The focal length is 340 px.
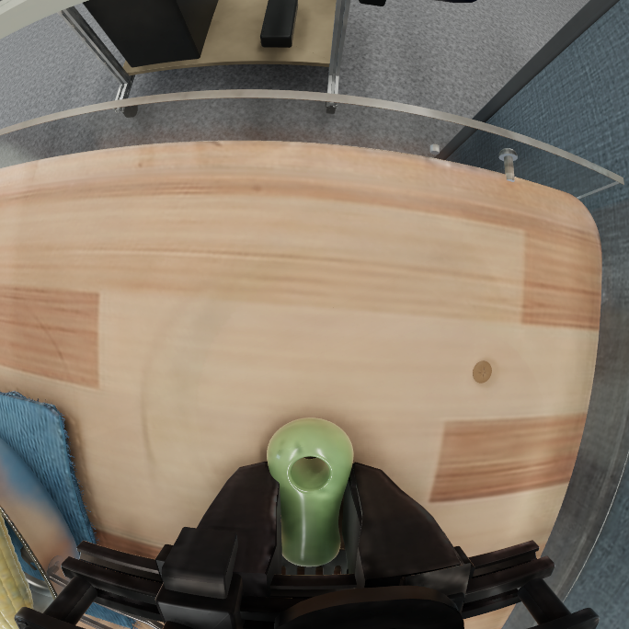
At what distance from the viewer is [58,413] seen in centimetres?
8.7

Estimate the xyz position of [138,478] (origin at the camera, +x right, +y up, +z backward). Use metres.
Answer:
(-0.058, -0.055, -0.094)

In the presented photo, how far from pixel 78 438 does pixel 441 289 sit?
128 millimetres

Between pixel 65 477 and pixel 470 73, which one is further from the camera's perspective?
pixel 470 73

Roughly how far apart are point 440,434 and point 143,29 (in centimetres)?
70.6

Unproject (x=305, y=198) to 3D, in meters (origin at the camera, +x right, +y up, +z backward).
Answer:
(-0.002, 0.033, -0.092)

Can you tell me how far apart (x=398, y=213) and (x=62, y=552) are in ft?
0.53

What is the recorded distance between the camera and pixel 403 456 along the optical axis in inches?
3.76

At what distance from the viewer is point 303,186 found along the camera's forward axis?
91mm

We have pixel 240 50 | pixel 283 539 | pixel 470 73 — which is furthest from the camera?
pixel 470 73

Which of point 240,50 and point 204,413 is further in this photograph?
point 240,50

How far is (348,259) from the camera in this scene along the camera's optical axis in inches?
3.65

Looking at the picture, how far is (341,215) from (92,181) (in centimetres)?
8.2

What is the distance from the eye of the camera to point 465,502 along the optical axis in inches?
3.82

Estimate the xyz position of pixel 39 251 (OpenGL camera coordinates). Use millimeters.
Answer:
(-95, 22, -90)

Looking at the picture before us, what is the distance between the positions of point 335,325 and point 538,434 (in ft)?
0.27

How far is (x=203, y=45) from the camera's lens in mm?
509

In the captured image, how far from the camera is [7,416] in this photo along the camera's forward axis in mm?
85

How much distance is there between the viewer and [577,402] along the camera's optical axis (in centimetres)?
9.7

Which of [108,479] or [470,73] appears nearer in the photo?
[108,479]

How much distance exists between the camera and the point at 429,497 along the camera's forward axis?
0.10 m

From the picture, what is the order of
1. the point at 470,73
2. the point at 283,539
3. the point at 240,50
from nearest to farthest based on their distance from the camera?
1. the point at 283,539
2. the point at 240,50
3. the point at 470,73

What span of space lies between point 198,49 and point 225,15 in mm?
134
